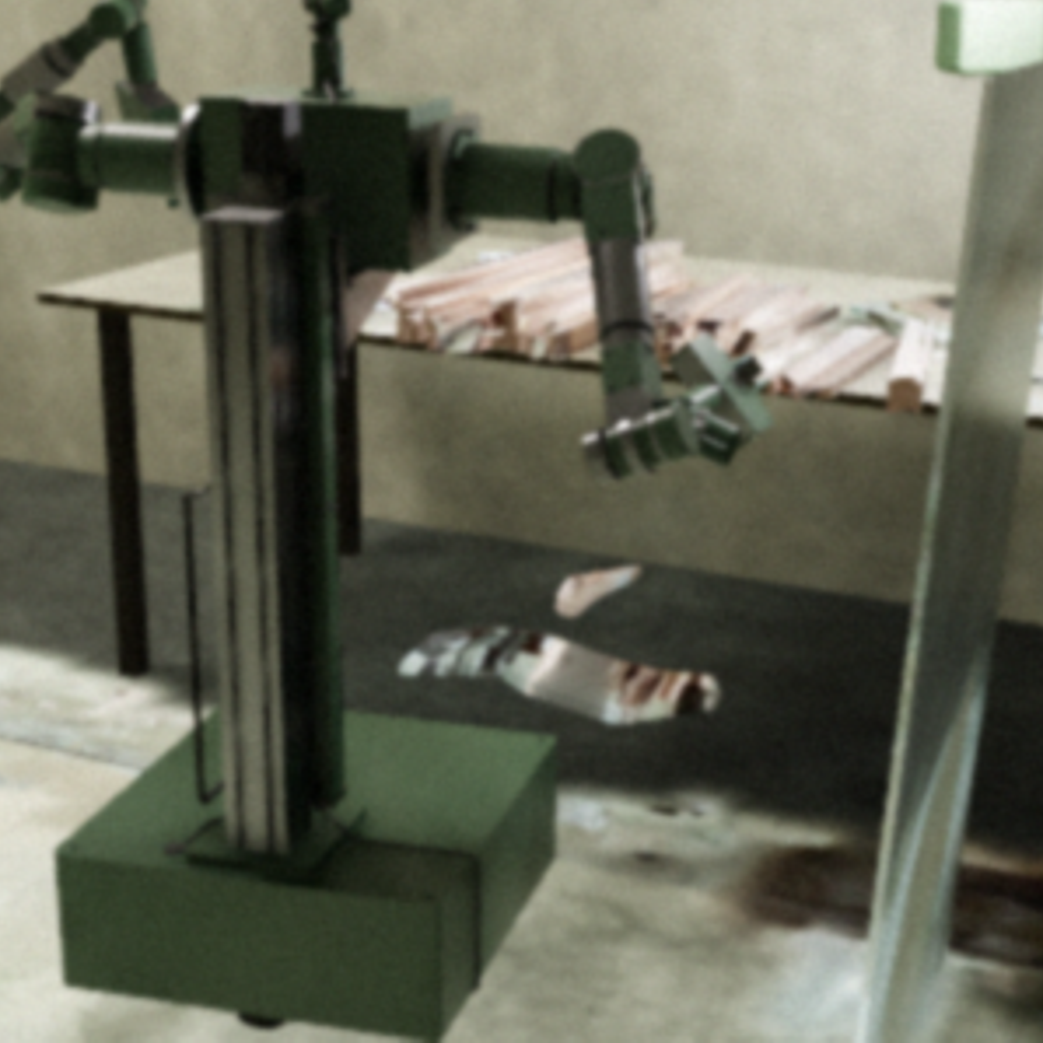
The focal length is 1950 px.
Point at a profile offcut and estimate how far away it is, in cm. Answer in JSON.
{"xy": [628, 701], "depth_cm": 312.6}
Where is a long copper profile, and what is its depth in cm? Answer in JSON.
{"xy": [911, 386], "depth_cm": 274.6}
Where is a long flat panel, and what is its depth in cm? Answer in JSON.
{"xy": [1006, 320], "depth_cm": 222.1}
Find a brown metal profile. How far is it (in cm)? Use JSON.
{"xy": [887, 351], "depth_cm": 304.4}
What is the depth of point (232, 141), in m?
2.397
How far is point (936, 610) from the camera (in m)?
2.155
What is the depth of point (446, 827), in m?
2.541
